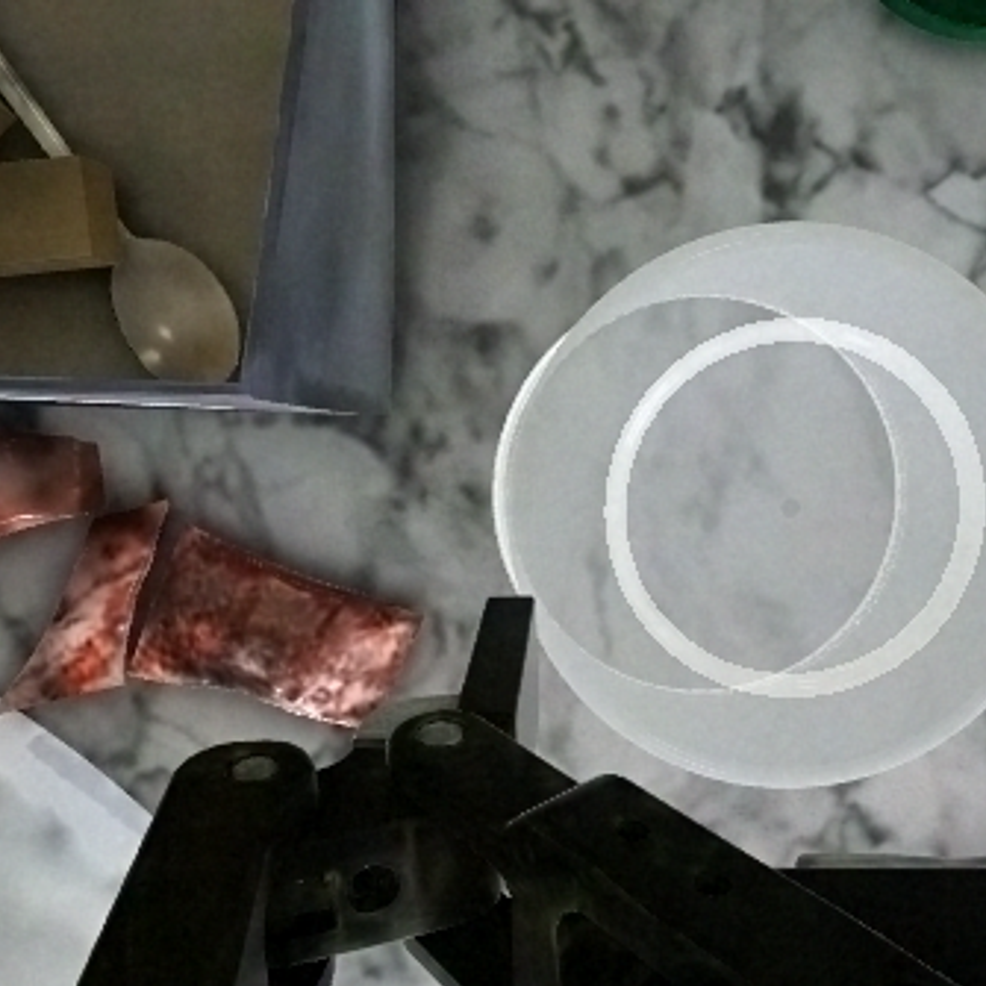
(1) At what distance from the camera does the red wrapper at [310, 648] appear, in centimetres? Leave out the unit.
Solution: 28.2
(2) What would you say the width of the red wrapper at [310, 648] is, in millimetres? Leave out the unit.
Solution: 36
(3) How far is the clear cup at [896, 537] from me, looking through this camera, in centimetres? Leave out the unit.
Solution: 15.8
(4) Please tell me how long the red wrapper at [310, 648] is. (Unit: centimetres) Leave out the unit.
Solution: 7.0
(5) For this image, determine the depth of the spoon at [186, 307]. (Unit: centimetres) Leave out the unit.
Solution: 28.3
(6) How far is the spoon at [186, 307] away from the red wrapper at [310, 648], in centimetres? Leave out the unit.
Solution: 9.9
